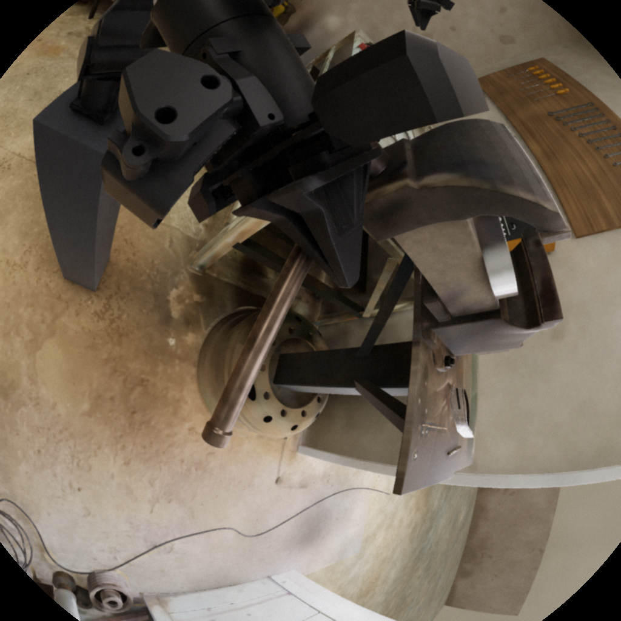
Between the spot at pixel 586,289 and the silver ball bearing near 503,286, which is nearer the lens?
For the silver ball bearing near 503,286 versus the spot at pixel 586,289, closer to the camera is the silver ball bearing near 503,286.
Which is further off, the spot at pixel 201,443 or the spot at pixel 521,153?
Of the pair the spot at pixel 201,443 and the spot at pixel 521,153, the one farther out is the spot at pixel 201,443.
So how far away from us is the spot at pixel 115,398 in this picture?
The range from the camera to the spot at pixel 115,398 is 73.9 cm.
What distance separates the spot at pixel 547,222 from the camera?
The distance from the camera to the spot at pixel 547,222 comes out to 11.4 cm.
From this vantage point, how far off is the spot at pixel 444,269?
Looking through the camera, the spot at pixel 444,269 is about 23.0 cm away.
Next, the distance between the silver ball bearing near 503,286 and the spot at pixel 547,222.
From the silver ball bearing near 503,286 to the spot at pixel 547,222 it is 9.9 cm.
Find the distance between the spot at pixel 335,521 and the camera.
From where the picture was taken, the spot at pixel 335,521 is about 134.7 cm away.
